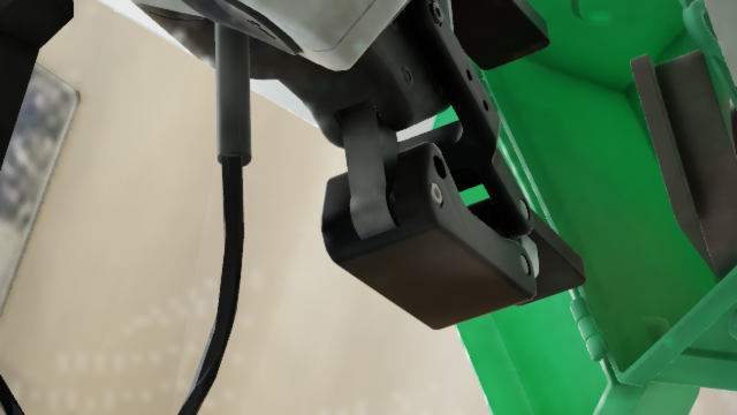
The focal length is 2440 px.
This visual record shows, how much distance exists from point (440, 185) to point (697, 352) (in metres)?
0.176

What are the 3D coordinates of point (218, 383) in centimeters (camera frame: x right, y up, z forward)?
(-12.4, -14.5, 200.9)

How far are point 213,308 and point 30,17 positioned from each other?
152.0cm

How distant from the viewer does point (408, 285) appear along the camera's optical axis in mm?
561

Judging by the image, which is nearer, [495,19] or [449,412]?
[495,19]

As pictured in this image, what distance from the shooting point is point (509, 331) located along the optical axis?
799 millimetres

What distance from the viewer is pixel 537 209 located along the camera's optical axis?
734 millimetres

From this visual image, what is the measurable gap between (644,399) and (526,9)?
0.428 ft

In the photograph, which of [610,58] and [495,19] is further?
[610,58]

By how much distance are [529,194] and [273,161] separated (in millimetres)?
1280

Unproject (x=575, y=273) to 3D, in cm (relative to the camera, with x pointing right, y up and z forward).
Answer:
(5.3, -1.7, 62.4)

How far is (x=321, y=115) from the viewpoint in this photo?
1.812ft

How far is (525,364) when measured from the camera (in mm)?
791

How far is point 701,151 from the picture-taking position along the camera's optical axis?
2.268 feet

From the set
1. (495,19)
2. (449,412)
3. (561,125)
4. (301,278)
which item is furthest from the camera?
(301,278)

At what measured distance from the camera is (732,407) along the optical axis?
61.59 inches

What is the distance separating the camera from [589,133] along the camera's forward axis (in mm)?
773
